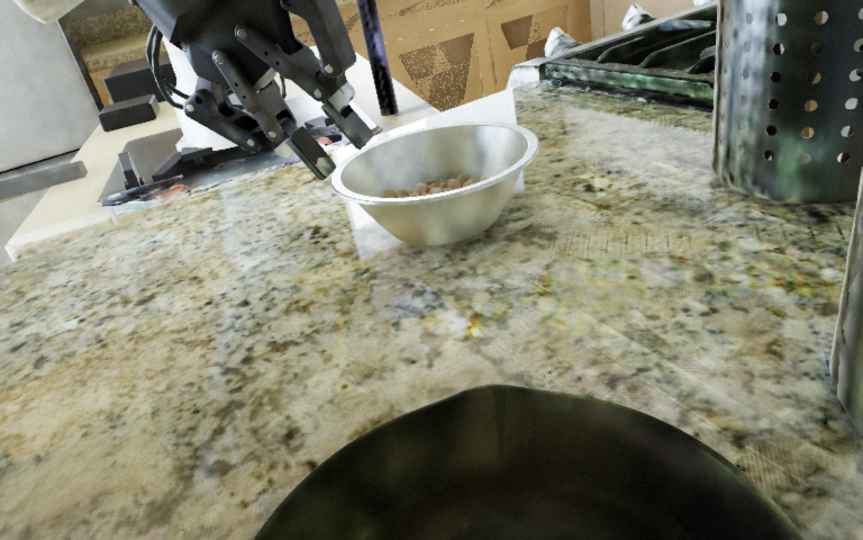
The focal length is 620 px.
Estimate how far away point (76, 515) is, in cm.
25.7
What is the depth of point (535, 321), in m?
0.315
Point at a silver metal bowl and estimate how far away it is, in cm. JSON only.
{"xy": [406, 153], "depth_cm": 46.6}
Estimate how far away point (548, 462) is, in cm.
22.3
